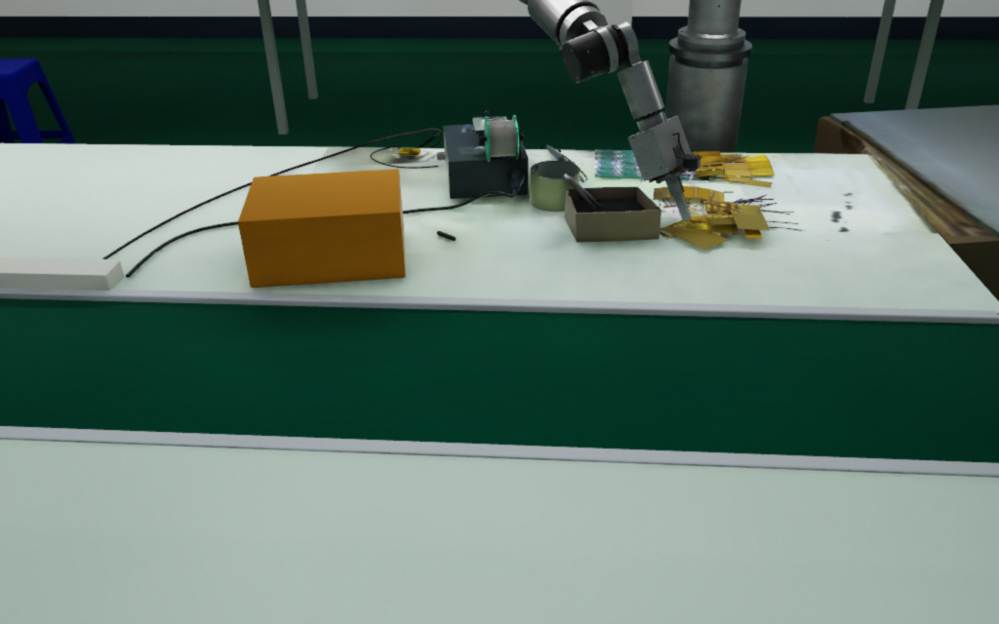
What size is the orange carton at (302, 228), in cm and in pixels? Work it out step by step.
Actual span ~ 23.4 cm
Edges: (240, 233), (403, 222)
Span in pixels = sqrt((403 - 240)**2 + (233 - 222)**2) = 163 px
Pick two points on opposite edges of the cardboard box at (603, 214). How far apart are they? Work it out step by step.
Actual span ~ 16.5 cm
Edges: (564, 215), (661, 213)
Span in pixels = sqrt((661 - 564)**2 + (215 - 213)**2) = 97 px
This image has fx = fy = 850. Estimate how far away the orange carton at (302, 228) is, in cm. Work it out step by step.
Distance from the camera = focal length * actual span / span in pixels = 850 * 23.4 / 163 = 122.0 cm
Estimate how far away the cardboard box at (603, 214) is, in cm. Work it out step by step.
Distance from the camera = focal length * actual span / span in pixels = 850 * 16.5 / 97 = 144.6 cm
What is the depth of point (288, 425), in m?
1.003
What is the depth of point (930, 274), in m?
1.274
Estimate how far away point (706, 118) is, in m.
1.757
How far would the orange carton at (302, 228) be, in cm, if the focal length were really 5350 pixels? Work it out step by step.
Distance from the camera = focal length * actual span / span in pixels = 5350 * 23.4 / 163 = 768.0 cm
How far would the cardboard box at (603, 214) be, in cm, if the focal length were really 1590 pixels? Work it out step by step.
Distance from the camera = focal length * actual span / span in pixels = 1590 * 16.5 / 97 = 270.5 cm
